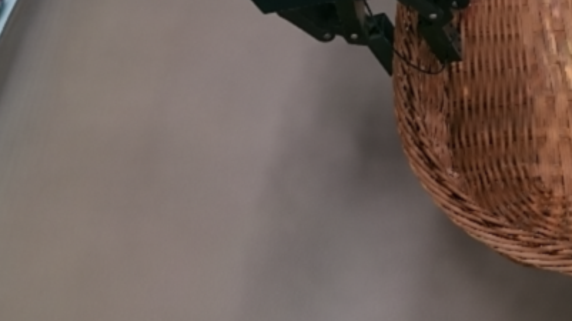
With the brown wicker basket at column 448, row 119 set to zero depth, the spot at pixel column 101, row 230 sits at 11cm.
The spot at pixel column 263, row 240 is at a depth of 70cm.
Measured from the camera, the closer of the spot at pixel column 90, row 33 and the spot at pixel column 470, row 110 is the spot at pixel column 470, row 110.
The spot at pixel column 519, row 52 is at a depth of 63cm.
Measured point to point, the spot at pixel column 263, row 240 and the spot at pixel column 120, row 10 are 29cm apart.
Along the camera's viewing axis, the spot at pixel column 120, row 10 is 84cm out.
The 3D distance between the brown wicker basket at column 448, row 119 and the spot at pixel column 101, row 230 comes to 31cm.
